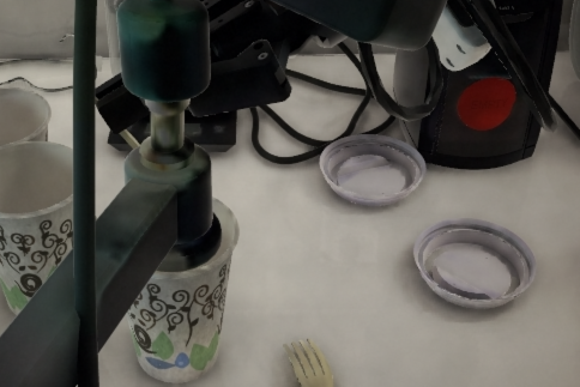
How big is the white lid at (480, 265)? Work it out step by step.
Actual size ≈ 9.1 cm
Edges: (414, 243), (531, 282)
Apparent size = √((531 − 414)² + (282 − 243)²) = 123 px
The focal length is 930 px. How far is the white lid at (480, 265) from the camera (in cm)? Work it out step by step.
Distance = focal length × actual size ÷ apparent size = 930 × 9.1 ÷ 123 = 68.8 cm
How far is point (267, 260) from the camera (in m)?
0.750
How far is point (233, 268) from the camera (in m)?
0.743
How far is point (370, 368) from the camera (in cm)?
65.5
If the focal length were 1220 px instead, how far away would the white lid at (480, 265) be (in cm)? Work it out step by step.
Distance = focal length × actual size ÷ apparent size = 1220 × 9.1 ÷ 123 = 90.3 cm
